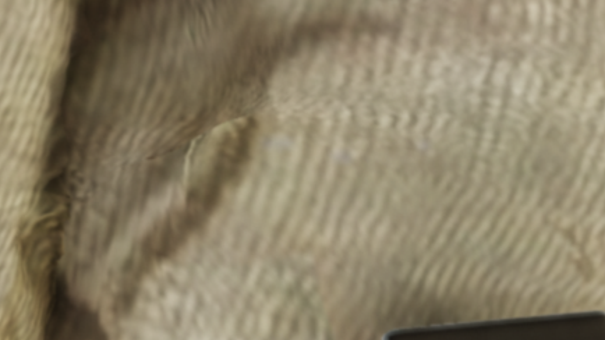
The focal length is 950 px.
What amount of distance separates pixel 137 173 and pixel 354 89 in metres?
0.047

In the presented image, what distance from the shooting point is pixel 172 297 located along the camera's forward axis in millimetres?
205

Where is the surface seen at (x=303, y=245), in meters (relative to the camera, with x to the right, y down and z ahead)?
(0.000, 0.016, 0.195)

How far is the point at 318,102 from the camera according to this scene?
0.609 ft

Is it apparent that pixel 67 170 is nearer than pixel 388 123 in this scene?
No

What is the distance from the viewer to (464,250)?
19.8 centimetres

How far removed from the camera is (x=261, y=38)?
0.627ft

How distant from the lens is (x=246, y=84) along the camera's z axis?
0.617 feet

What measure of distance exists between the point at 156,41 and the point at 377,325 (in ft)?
0.251

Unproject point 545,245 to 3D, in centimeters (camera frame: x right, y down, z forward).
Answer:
(5.1, 1.6, 19.6)

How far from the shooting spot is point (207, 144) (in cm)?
18.4

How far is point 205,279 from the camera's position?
20.0cm

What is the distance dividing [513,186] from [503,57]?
2.6cm

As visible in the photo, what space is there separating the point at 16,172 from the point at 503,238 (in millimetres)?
99

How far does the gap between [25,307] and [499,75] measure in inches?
4.42

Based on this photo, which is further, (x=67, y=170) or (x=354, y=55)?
(x=67, y=170)

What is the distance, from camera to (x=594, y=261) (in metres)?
0.198

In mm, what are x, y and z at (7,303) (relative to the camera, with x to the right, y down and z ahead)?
(-61, 28, 202)

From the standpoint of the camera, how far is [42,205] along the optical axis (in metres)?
0.205
